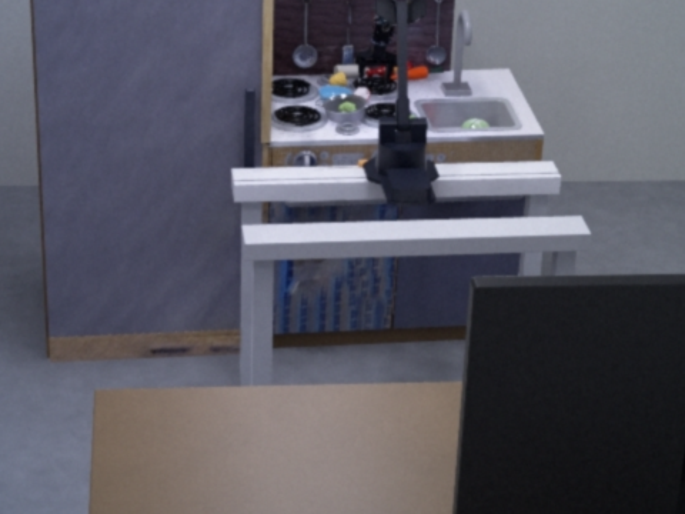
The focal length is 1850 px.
For this image, determine the depth of the surface at (684, 257). Use feet. Roughly is fine. Return JSON.
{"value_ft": 16}
Depth of the surface at (396, 22) from the viewer (feet)? Roughly is fine. Return JSON.
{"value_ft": 13}
Range to the silver pot at (331, 104) (feet)? Roughly is fine. Return JSON.
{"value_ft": 14}
What is the depth value of the silver ladle at (300, 54) (feet)? Roughly is fine. Return JSON.
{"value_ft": 14}
Quick one: the surface at (403, 253) or the surface at (34, 250), which is farther out from the camera? Return JSON.
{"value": "surface at (34, 250)"}
How far from the camera would you say the surface at (106, 177) is (feet)? Roughly is fine. Return JSON.
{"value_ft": 13}
At what distance from the camera does the surface at (197, 209) appear (feet)? Roughly is fine. Return JSON.
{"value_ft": 13}
